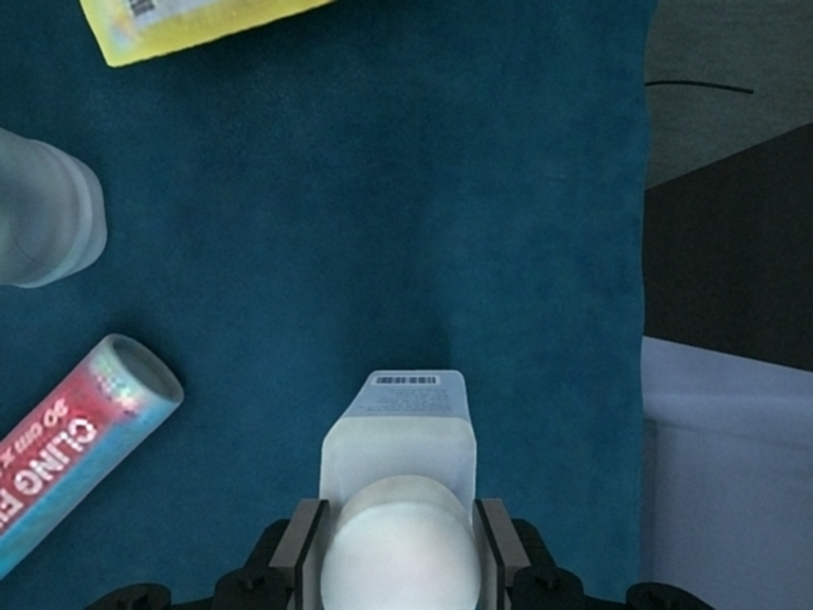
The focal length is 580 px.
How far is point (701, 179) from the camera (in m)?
0.458
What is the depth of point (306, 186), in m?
0.286
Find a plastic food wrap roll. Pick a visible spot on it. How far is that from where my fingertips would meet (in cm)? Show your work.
Where the fingertips would meet: at (400, 547), depth ≈ 14.3 cm
Plastic food wrap roll: at (38, 459), depth ≈ 25.0 cm
Ahead = object depth − fingertip depth = 25.0 − 14.3 = 10.7 cm
Right of the fingertips ≈ -15.6 cm
Down from the fingertips ≈ 0.7 cm
Straight-line distance = √(ahead² + right² + down²) = √(10.7² + (-15.6)² + 0.7²) = 18.9 cm
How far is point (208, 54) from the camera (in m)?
0.285
